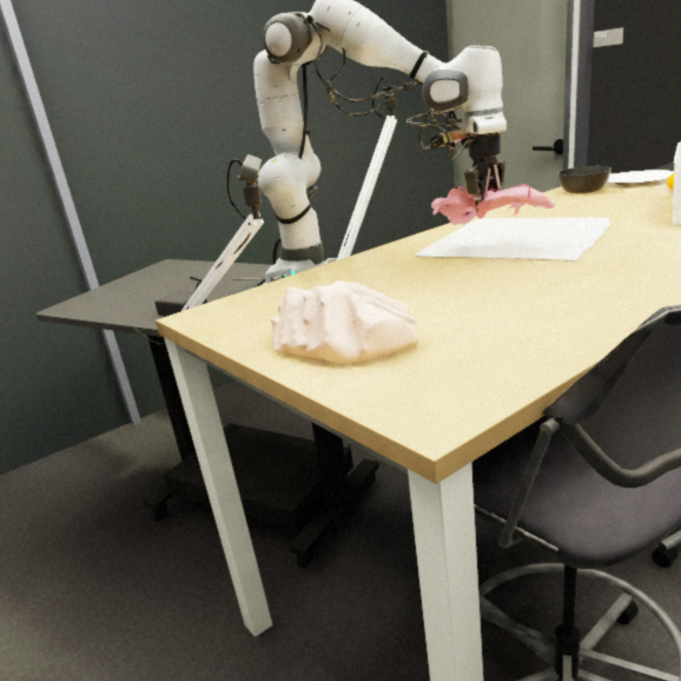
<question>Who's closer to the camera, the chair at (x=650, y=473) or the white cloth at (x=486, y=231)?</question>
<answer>the chair</answer>
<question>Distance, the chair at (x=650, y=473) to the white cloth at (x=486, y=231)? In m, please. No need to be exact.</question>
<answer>1.1 m</answer>
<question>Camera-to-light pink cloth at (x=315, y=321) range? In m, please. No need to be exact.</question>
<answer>1.1 m</answer>
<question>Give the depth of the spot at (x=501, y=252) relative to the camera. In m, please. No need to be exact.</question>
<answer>1.6 m</answer>
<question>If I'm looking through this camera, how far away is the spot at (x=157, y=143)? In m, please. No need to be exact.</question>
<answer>3.0 m</answer>
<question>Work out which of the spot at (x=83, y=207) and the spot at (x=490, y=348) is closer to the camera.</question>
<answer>the spot at (x=490, y=348)</answer>
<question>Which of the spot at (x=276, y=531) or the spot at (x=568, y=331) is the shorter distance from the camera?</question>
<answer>the spot at (x=568, y=331)</answer>
